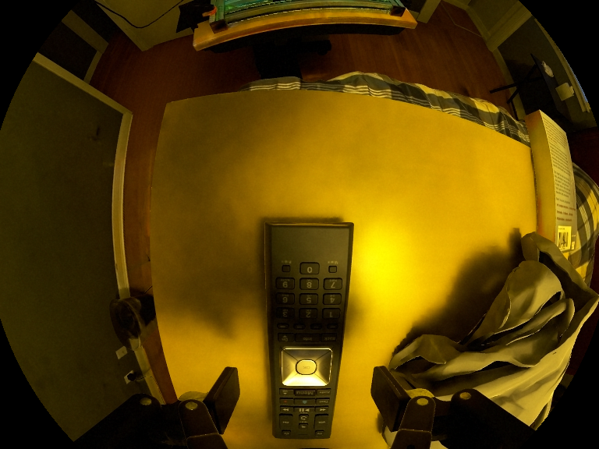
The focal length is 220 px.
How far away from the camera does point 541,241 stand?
0.105 metres

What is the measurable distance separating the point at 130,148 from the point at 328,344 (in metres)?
1.840

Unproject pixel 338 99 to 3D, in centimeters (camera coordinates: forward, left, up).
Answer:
(14.3, -3.0, 9.5)

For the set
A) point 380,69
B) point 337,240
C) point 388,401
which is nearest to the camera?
point 388,401

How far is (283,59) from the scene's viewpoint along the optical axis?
1.089 metres

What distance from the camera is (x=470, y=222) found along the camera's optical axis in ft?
0.470

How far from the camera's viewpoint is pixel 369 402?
14.5 centimetres

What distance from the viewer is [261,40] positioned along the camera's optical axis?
1.360ft

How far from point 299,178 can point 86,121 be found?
1.651 m

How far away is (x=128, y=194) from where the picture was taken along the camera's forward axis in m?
1.232

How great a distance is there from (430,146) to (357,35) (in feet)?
5.917

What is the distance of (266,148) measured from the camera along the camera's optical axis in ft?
0.471

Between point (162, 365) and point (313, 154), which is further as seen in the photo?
point (162, 365)

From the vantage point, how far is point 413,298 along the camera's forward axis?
144mm

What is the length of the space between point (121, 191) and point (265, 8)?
156.5 cm

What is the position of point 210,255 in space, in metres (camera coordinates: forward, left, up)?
(0.144, 0.064, -0.022)

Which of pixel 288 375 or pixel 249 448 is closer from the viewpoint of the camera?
pixel 288 375
